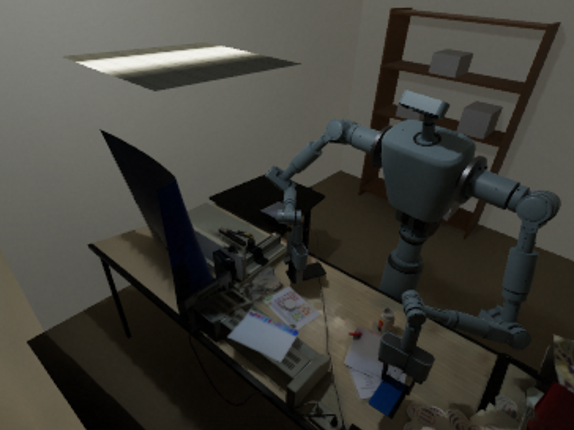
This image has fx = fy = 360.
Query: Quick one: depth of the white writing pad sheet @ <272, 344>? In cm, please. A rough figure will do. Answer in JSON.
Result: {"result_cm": 126}
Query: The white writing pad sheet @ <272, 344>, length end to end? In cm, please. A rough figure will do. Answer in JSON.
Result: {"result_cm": 21}
